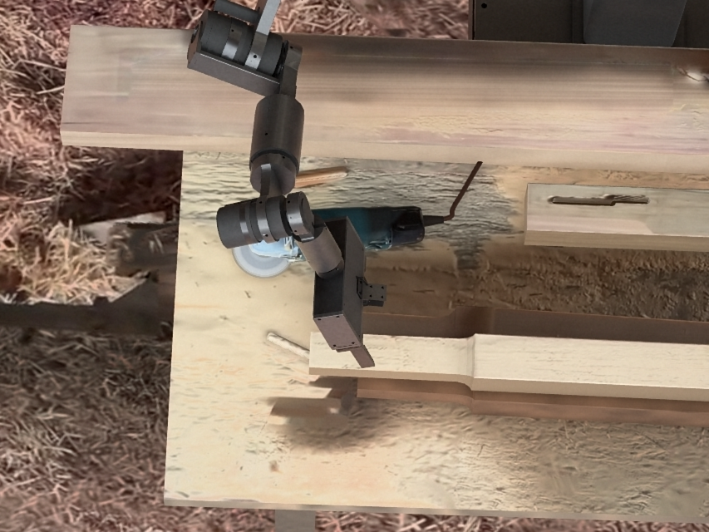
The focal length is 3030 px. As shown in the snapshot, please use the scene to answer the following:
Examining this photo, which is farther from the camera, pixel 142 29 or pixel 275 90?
pixel 142 29

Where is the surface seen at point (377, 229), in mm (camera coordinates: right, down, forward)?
(34, -53, 4467)

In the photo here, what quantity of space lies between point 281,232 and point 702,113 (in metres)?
0.80

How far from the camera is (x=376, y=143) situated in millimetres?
4510

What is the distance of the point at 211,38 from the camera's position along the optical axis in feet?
13.91

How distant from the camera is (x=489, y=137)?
14.808ft

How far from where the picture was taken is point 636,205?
4483mm

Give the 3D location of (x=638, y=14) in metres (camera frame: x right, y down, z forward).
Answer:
(0.462, -0.408, 4.924)

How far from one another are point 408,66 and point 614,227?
0.40m

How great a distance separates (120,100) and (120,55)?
2.87 inches

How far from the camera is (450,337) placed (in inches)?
173.77

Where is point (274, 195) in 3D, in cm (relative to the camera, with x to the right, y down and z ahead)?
(-10.8, -9.5, 410.5)

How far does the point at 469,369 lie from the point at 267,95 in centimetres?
48.6

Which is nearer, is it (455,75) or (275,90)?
(275,90)

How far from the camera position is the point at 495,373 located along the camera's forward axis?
169.81 inches

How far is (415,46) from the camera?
4.56m

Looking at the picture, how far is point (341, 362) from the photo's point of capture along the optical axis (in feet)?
14.23

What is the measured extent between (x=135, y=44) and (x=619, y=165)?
74.9cm

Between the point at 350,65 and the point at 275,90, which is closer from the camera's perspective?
the point at 275,90

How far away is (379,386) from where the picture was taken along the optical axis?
14.420 ft

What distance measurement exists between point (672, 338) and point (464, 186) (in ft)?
1.29
